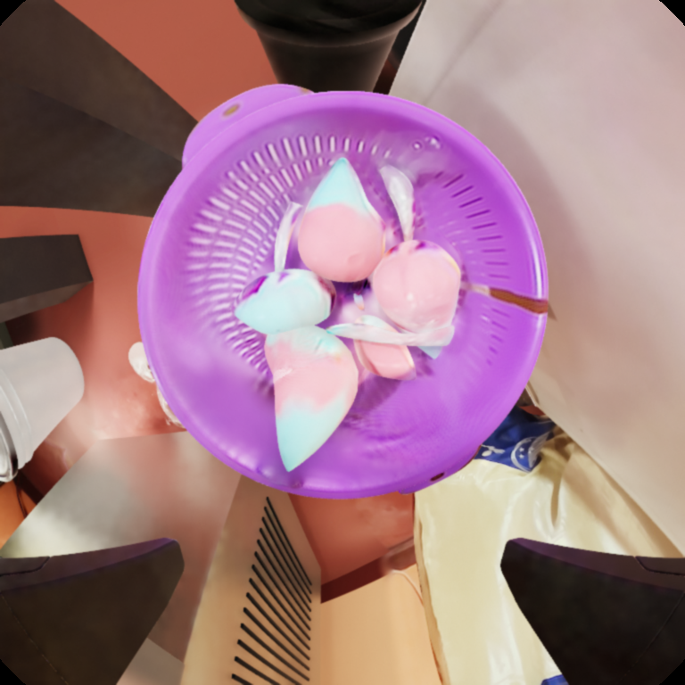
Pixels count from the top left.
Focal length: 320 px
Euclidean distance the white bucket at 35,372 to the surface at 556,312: 104.3 centimeters.
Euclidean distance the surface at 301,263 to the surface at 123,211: 35.0 centimeters.
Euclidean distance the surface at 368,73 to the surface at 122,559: 61.6 centimeters.
